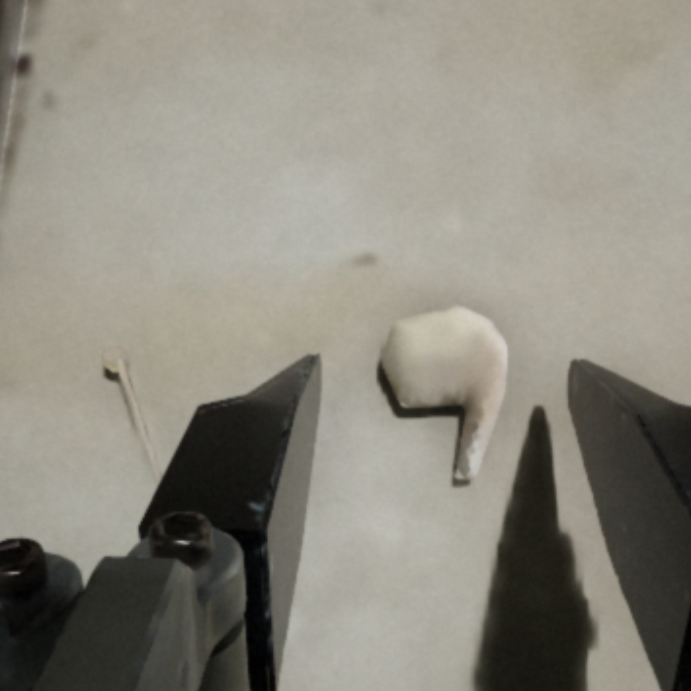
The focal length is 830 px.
Compare the depth of the point at column 100, row 592 and the thin pale stick at column 112, row 358; which is closer to the camera?

point at column 100, row 592

Find the distance between the thin pale stick at column 112, row 358 and the cream scrap at column 428, row 364. (in cm) Digits only.

5.5

Where along the depth axis is the cream scrap at column 428, row 364, counting from the camera? (in cm) Digits only.

13.8

